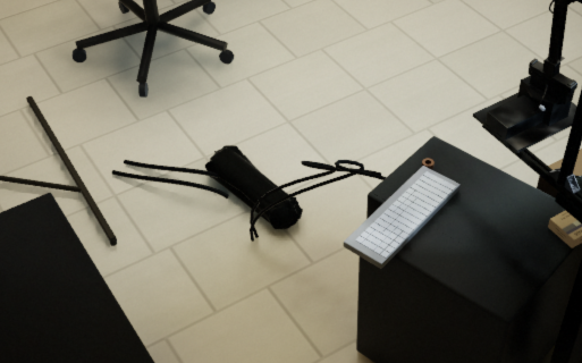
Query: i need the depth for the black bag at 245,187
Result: 9.5 feet
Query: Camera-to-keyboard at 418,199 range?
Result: 7.2 feet
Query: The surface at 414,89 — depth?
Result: 11.0 feet
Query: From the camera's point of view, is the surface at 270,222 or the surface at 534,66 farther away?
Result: the surface at 270,222
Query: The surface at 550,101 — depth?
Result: 6.4 feet
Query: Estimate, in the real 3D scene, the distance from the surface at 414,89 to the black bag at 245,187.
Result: 2.8 feet
